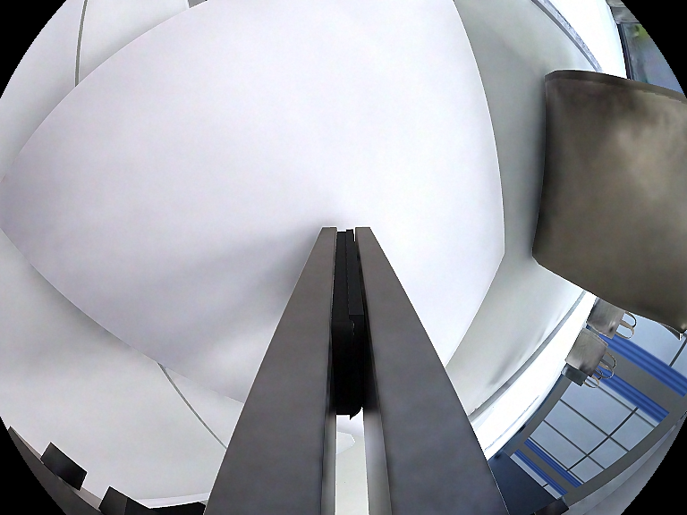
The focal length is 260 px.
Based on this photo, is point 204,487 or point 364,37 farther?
point 204,487

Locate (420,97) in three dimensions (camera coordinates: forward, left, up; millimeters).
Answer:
(90, -32, 66)

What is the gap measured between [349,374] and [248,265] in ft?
0.12

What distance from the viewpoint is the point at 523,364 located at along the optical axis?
0.46m

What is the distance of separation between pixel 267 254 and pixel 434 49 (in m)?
0.12

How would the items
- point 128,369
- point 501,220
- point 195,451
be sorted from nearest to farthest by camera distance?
point 128,369, point 195,451, point 501,220

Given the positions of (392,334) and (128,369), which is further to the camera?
(128,369)

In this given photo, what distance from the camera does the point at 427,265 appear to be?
11.8cm

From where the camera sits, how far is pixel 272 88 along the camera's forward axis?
5.3cm

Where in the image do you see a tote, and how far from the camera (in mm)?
(586, 348), 1056 mm

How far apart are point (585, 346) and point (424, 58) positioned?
1.89 m

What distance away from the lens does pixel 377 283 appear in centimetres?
4.2

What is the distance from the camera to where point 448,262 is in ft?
0.44

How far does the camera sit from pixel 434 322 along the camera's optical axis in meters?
0.14

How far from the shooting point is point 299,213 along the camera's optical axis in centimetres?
6.7

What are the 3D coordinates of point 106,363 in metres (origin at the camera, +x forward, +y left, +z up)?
(0.051, 0.071, -0.032)

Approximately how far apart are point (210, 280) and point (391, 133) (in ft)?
0.24

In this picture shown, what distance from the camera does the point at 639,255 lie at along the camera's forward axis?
0.12 meters
